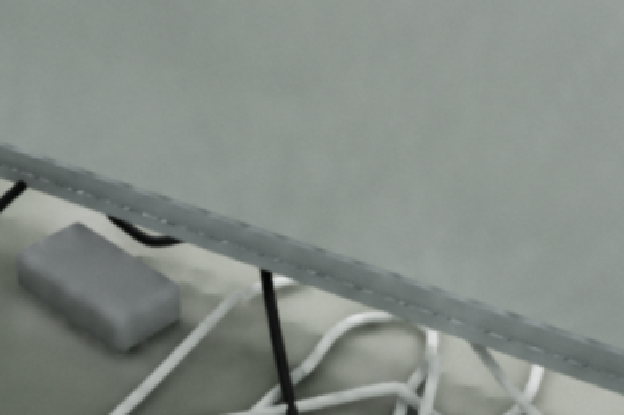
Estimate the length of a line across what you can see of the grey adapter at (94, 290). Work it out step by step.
True size: about 6.4 cm
Edge pixels: (72, 322), (123, 249)
Size in pixels = sqrt((123 - 72)^2 + (322 - 249)^2) = 89 px
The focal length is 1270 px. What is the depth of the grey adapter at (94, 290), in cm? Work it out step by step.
Distance = focal length * true size / size in pixels = 1270 * 6.4 / 89 = 91.3 cm
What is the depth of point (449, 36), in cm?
68.1
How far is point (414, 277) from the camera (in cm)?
77.2
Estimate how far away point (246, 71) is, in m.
0.76
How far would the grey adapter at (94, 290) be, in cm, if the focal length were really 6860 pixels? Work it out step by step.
Distance = focal length * true size / size in pixels = 6860 * 6.4 / 89 = 493.3 cm
